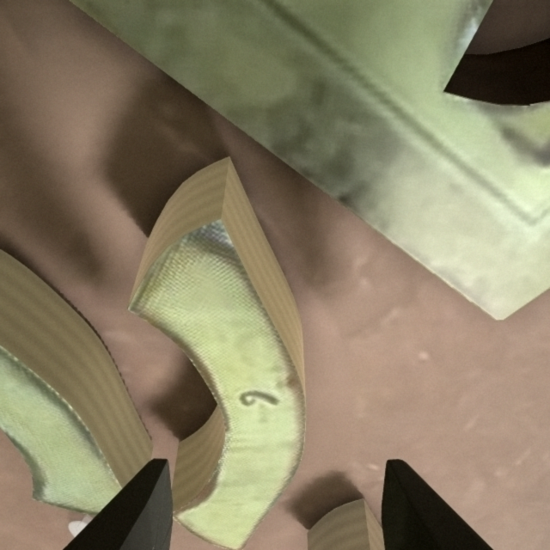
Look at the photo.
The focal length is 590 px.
<question>Report the depth value at the surface at x=446, y=528. Answer in a sentence.</question>
<answer>Looking through the camera, the surface at x=446, y=528 is about 3.1 inches away.</answer>
<question>What's the range from the camera to the surface at x=204, y=510? Answer in a sentence.</question>
<answer>The distance from the camera to the surface at x=204, y=510 is 5.3 inches.</answer>
<question>Taking 6 inches as the threshold, is the surface at x=113, y=524 beyond it from the camera?</question>
<answer>No</answer>
<question>How much is the distance from the surface at x=113, y=524 to the surface at x=422, y=87? Answer in a sentence.</question>
<answer>The 3D distance between the surface at x=113, y=524 and the surface at x=422, y=87 comes to 2.8 inches.</answer>
<question>Estimate the real-world distance between the surface at x=389, y=158 and the surface at x=267, y=302. Answer in a sentence.</question>
<answer>The vector from the surface at x=389, y=158 to the surface at x=267, y=302 has a length of 1.3 inches.</answer>
